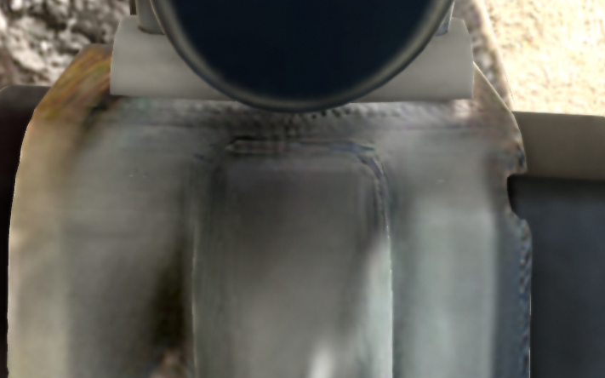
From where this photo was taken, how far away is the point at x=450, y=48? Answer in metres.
Around 0.143 metres.
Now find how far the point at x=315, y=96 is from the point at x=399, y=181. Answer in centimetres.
Around 4.4 centimetres.
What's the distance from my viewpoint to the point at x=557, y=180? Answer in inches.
Around 4.9 inches.
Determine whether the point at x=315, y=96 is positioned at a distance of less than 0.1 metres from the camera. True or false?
True.
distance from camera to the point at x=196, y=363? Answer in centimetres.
Around 9.9 centimetres.
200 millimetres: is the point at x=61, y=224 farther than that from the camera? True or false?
False.
